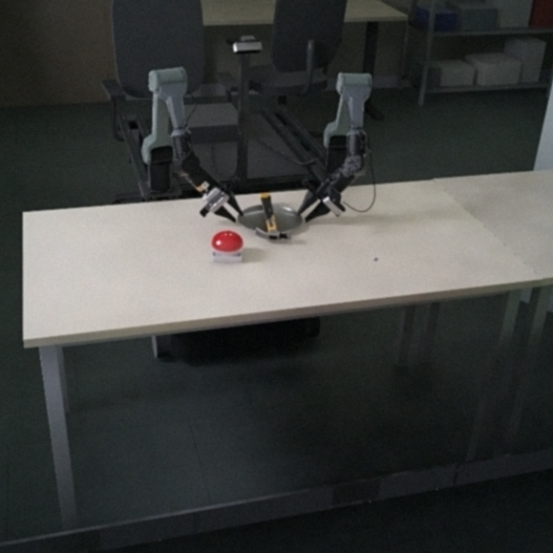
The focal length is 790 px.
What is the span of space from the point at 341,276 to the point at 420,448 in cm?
83.8

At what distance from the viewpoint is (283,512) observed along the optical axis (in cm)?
237.6

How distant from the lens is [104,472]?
8.263ft

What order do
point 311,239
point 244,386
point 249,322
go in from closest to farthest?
point 249,322
point 311,239
point 244,386

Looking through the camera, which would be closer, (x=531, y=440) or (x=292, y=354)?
(x=531, y=440)

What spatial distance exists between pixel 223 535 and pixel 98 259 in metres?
0.89

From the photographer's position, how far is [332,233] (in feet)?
7.81

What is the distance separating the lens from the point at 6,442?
103.01 inches

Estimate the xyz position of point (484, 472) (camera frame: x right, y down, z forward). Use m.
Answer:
(0.667, 0.627, 2.537)

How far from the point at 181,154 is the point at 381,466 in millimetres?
1199

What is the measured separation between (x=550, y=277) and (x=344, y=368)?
1048mm

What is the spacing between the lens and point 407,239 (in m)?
2.37

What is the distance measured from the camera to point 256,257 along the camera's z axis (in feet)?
7.33

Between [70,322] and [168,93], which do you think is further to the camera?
[168,93]

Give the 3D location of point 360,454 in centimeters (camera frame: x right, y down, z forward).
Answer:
(28.1, 59.3, 264.0)

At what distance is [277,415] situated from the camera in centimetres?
279.0

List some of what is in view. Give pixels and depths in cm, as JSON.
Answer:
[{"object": "red button", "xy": [229, 241], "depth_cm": 217.3}]

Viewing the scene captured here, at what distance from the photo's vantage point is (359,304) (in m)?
2.06
